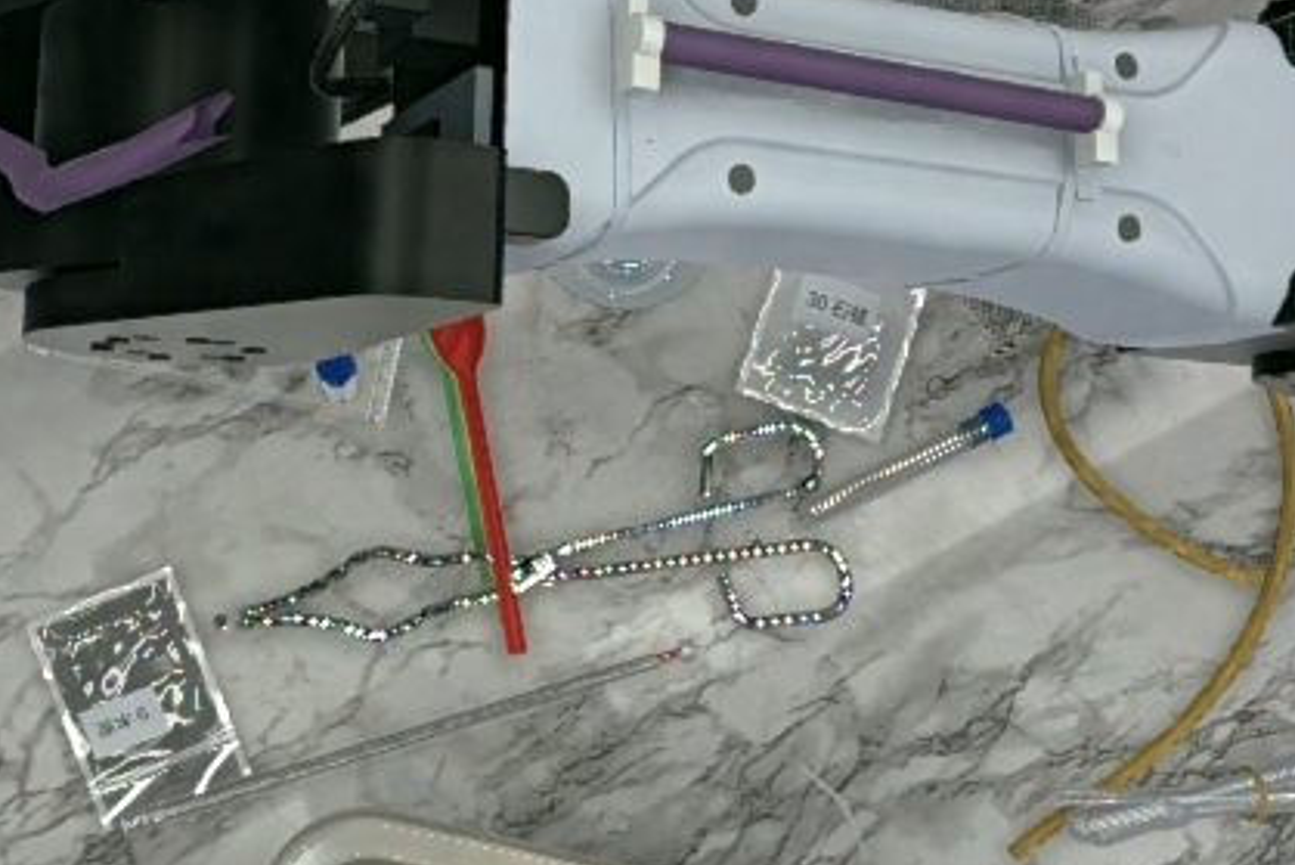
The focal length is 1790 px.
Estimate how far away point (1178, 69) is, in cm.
35.1
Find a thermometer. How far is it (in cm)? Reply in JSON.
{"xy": [156, 813], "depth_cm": 63.7}
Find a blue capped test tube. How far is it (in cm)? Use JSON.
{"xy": [834, 494], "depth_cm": 65.9}
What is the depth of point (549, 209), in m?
0.294
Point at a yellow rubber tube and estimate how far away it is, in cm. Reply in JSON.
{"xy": [1287, 531], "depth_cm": 66.6}
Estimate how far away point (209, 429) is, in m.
0.667
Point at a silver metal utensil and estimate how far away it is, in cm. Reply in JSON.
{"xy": [549, 572], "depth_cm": 65.6}
